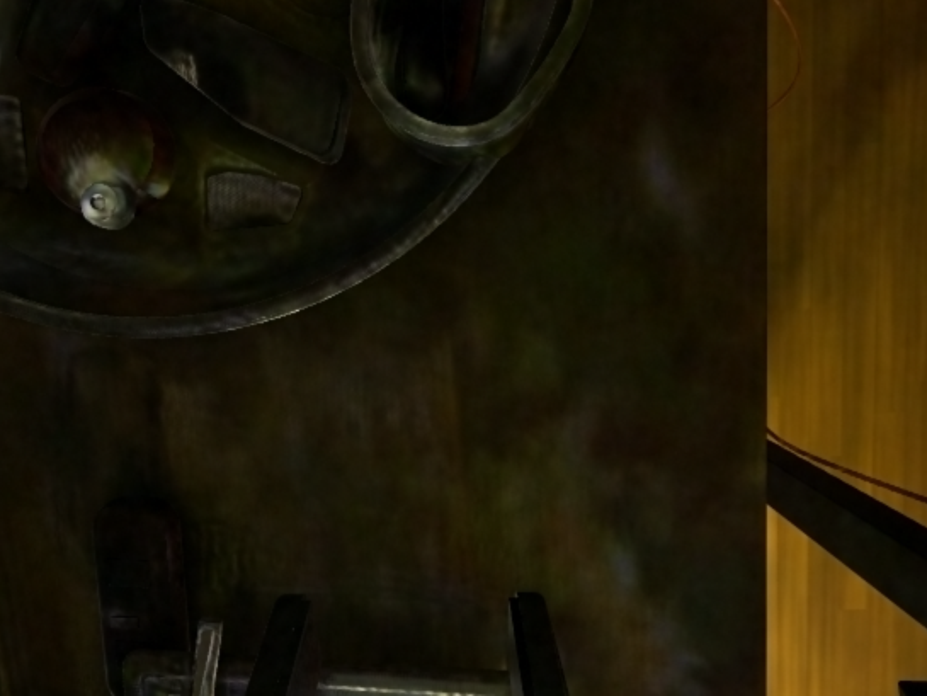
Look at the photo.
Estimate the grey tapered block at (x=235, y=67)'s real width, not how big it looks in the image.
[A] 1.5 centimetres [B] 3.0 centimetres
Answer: [B] 3.0 centimetres
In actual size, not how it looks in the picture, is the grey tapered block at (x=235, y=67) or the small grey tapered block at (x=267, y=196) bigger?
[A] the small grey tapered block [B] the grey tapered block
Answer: [B] the grey tapered block
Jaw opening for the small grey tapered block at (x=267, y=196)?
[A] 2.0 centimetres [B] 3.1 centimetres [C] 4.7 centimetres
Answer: [A] 2.0 centimetres
